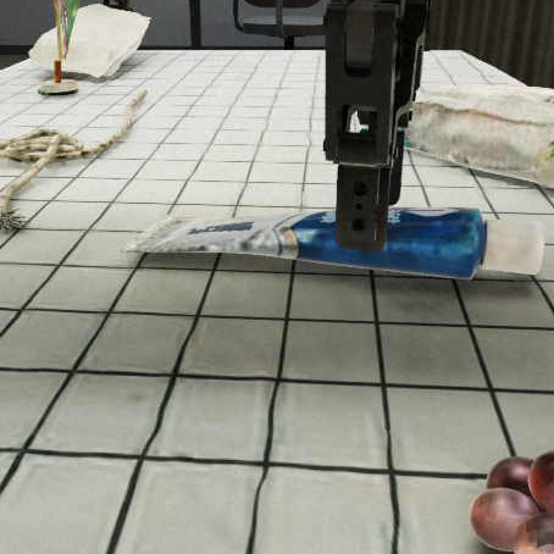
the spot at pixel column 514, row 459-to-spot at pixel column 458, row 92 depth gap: 33.6 cm
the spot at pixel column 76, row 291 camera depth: 34.1 cm
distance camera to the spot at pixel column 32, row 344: 29.6 cm
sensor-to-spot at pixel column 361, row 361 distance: 28.5 cm
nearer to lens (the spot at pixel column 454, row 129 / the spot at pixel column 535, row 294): The spot at pixel column 535, row 294
